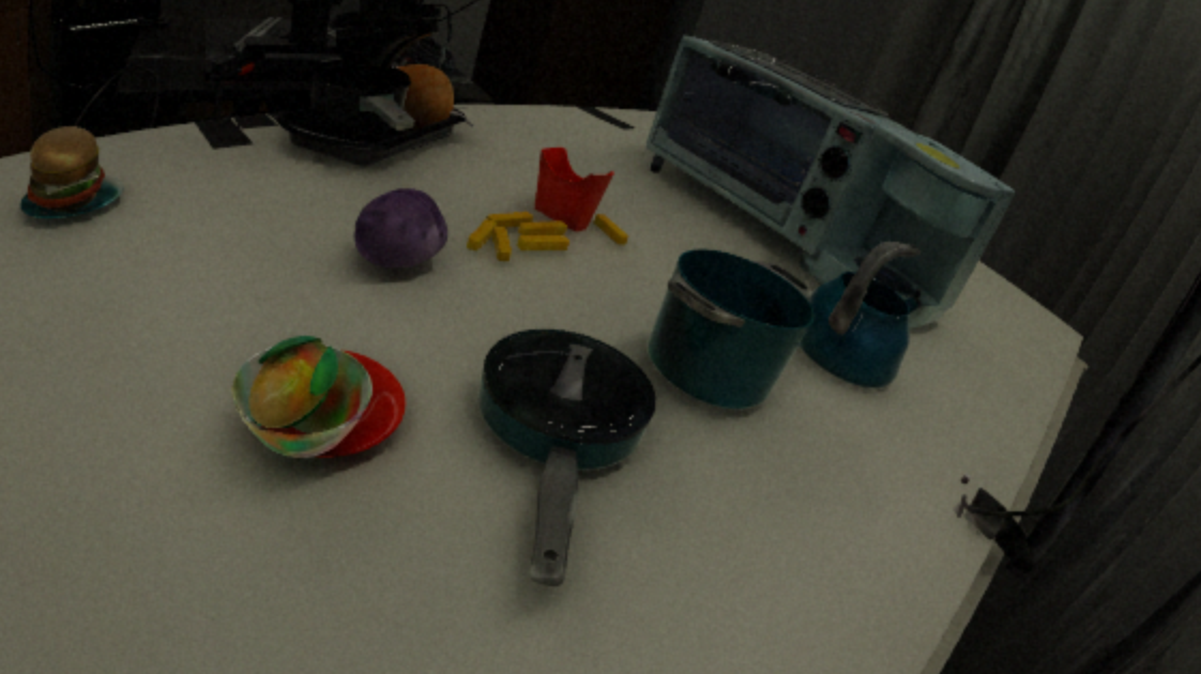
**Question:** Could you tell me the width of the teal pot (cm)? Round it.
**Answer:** 11 cm.

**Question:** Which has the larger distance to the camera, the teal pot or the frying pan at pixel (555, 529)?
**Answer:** The teal pot.

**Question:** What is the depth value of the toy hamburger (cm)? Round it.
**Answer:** 43 cm.

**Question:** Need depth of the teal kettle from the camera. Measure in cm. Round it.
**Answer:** 59 cm.

